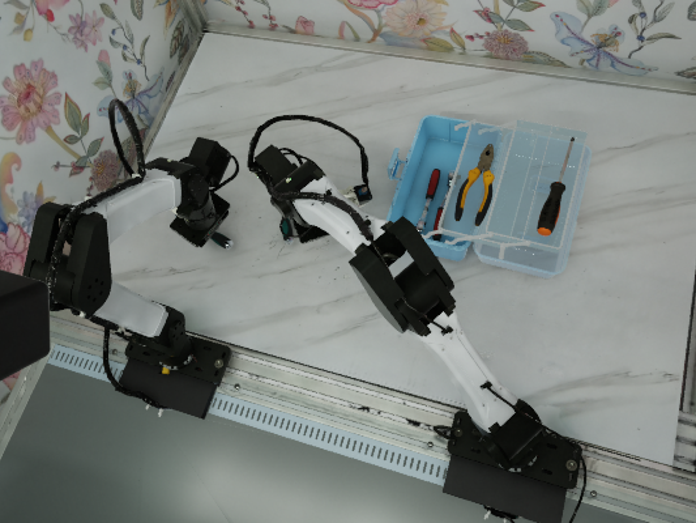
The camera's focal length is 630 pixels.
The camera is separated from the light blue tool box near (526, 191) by 1092 mm.
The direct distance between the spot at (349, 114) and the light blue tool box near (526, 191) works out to 439 mm.
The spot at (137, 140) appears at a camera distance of 905 mm.
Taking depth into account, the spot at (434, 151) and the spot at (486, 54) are 272 mm apart.
